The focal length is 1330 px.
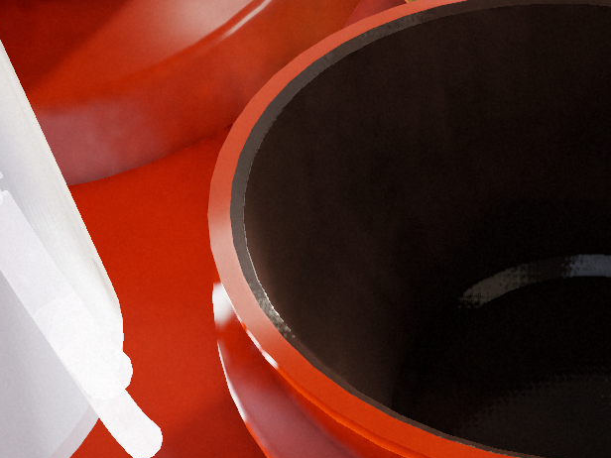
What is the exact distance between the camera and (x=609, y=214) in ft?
0.600

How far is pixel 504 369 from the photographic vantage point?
7.13 inches

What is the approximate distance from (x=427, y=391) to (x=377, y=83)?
0.044 m

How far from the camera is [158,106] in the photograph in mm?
223

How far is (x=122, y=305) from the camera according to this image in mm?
205

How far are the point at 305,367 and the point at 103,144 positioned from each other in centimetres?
10.8

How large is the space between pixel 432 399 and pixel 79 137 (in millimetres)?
79

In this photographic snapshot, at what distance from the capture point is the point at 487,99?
0.174 metres

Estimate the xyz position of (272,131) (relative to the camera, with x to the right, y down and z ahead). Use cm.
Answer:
(-0.4, -1.1, 15.1)

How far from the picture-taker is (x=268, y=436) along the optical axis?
5.32 inches

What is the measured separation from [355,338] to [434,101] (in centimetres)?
3.2

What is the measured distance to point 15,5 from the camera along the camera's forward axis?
0.794ft

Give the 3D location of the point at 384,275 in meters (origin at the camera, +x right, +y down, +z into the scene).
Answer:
(0.010, 0.006, 0.174)

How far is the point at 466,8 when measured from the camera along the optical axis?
0.540 ft

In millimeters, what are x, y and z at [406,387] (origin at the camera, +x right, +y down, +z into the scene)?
(13, 21, 181)

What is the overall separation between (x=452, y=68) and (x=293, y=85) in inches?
0.99

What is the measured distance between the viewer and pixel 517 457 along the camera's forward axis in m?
0.116
